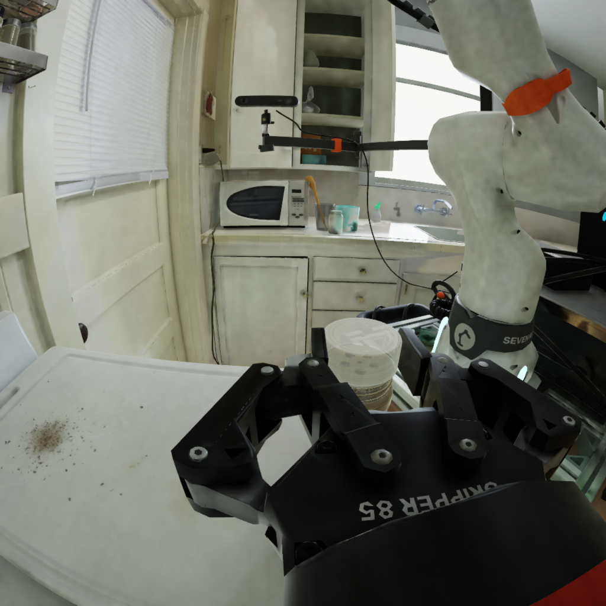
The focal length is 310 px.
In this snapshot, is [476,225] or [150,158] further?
[150,158]

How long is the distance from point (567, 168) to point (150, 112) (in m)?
1.267

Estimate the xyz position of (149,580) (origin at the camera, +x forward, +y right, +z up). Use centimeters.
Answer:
(11.5, -9.5, -17.1)

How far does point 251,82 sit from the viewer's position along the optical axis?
1223 millimetres

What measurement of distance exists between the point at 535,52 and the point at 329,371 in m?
0.324

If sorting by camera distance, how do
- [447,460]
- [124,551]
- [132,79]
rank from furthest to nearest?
[132,79], [124,551], [447,460]

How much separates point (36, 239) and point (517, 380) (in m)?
0.659

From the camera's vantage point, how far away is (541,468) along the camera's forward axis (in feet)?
0.200

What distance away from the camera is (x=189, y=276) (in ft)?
4.627

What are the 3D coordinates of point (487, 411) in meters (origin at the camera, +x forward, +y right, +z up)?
(0.116, 0.085, -0.049)

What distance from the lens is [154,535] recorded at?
0.483 ft

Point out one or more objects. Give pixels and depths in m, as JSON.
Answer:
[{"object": "microwave", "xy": [263, 199], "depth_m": 1.515}, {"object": "drawer", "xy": [363, 273], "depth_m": 1.487}]

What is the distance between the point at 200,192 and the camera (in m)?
1.366

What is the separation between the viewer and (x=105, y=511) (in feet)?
0.507

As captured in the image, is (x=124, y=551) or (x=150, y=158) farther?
(x=150, y=158)

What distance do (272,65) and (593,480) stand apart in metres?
1.861

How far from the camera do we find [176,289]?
142.1 cm

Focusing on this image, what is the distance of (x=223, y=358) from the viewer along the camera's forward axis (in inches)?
68.22
